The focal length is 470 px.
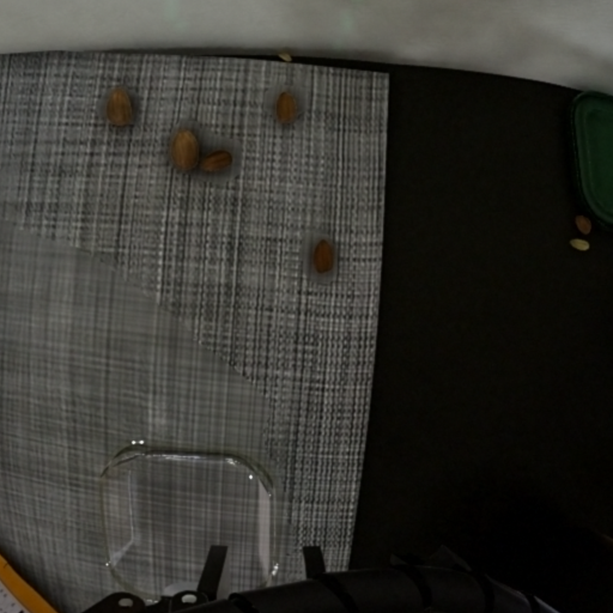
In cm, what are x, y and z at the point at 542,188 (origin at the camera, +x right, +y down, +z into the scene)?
(14.3, -7.0, 25.3)

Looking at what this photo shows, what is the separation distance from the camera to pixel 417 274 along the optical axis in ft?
0.810

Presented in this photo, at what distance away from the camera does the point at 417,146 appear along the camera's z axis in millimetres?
247

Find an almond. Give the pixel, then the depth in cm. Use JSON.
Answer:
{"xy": [184, 141], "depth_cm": 22.5}

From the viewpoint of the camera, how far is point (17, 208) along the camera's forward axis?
0.227 m

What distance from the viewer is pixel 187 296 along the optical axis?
23.5cm

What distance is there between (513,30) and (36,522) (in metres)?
0.389

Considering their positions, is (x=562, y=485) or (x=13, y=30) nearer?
(x=13, y=30)

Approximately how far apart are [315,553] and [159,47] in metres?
0.271

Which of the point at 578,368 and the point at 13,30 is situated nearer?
the point at 13,30

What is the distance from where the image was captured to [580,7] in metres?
0.171

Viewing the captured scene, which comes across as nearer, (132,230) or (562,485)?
(132,230)

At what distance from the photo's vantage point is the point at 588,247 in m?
0.253

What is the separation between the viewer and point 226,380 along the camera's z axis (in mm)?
237

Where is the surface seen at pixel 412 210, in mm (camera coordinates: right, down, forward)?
(58, -52, 247)

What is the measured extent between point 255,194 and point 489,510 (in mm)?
228

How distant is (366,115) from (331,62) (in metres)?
0.039

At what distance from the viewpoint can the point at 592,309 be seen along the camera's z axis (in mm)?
256
